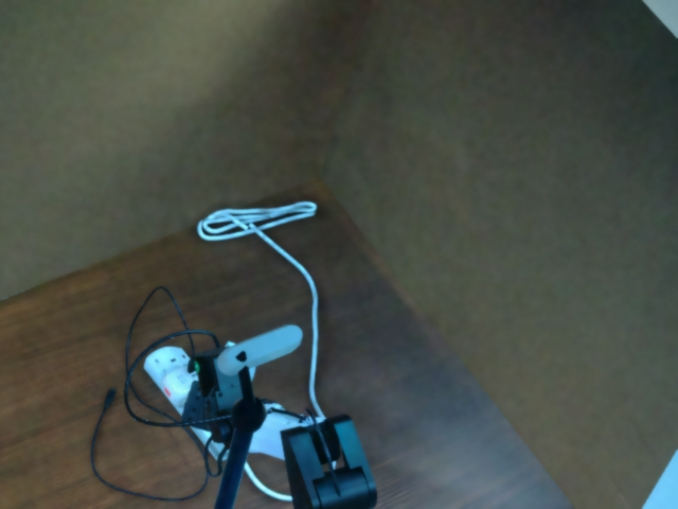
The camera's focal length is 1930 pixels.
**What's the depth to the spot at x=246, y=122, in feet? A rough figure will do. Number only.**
10

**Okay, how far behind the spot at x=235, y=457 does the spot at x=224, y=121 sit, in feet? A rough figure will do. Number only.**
3

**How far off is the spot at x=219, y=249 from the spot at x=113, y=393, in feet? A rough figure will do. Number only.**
1

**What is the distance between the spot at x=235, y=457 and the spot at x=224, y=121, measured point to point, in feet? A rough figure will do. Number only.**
4

